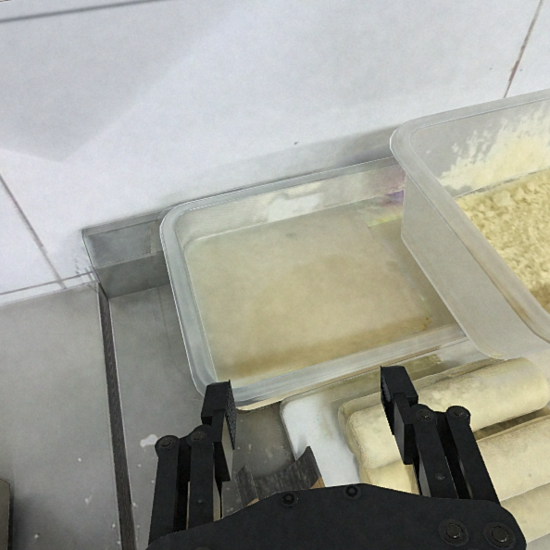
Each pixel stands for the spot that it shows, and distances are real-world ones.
Point (392, 381) and point (539, 269) sit about 0.342 metres from each other.
From the lens, point (539, 269) is about 0.437 metres away.
In camera coordinates, point (324, 543) has a depth of 0.113 metres.
The front-to-back separation from point (356, 525) back to point (71, 468) is 0.368 metres.
